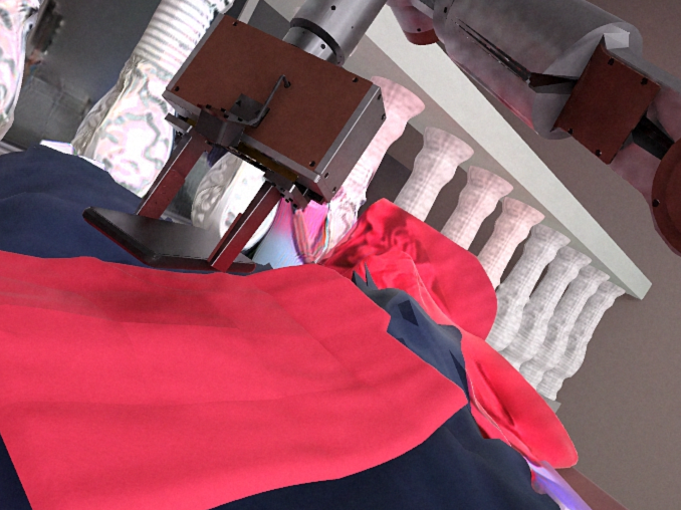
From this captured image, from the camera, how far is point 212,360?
12.94 inches

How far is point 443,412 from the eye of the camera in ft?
1.381

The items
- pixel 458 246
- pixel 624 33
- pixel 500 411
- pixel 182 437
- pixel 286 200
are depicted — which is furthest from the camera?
pixel 458 246

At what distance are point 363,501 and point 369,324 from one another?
19.4cm

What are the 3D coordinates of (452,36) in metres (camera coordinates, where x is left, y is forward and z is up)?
(-0.078, 0.338, 0.152)

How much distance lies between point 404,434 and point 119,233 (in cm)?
25.7

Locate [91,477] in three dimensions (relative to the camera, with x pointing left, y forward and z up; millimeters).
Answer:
(99, 189, -88)

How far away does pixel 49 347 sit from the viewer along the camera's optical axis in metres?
0.241

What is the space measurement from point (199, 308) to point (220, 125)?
152mm

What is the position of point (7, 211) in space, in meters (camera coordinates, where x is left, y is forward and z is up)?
(0.325, 0.464, 0.043)

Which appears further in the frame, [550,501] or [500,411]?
[500,411]

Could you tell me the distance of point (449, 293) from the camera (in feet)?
3.600

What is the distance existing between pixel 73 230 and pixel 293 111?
0.947 ft

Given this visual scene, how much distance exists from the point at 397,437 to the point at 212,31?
348 mm

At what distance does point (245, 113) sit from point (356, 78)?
0.275ft

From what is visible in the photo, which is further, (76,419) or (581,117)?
(581,117)

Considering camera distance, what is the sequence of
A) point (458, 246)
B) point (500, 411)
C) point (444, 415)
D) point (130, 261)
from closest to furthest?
1. point (444, 415)
2. point (130, 261)
3. point (500, 411)
4. point (458, 246)

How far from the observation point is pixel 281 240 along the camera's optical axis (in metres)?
0.843

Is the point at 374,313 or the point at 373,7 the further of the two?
the point at 374,313

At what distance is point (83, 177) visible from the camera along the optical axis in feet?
1.901

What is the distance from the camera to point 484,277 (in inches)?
47.40

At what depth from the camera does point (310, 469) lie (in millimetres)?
293

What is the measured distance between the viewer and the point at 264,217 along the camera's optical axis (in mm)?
365
